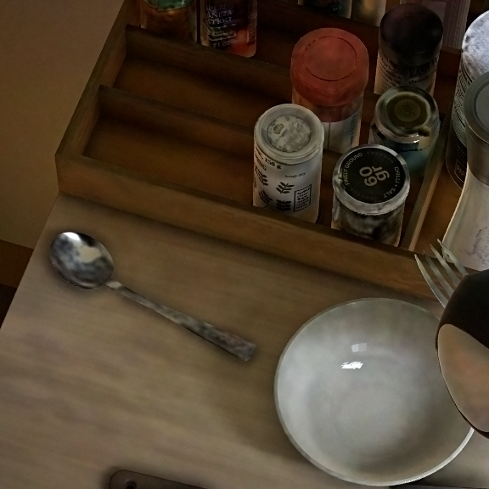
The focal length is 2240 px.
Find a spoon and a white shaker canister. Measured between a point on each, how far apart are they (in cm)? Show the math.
Spoon: pixel (85, 260), depth ≈ 164.9 cm
White shaker canister: pixel (291, 142), depth ≈ 157.2 cm
Gap in the image plane ≈ 17.4 cm
Depth gap = 164.9 - 157.2 = 7.7 cm
Distance = √(gap in the image plane² + depth gap²) = √(17.4² + 7.7²) = 19.0 cm
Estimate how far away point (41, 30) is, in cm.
288.6
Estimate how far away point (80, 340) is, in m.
1.619
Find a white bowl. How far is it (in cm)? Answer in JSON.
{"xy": [389, 391], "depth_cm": 160.0}
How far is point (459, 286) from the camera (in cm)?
119.0
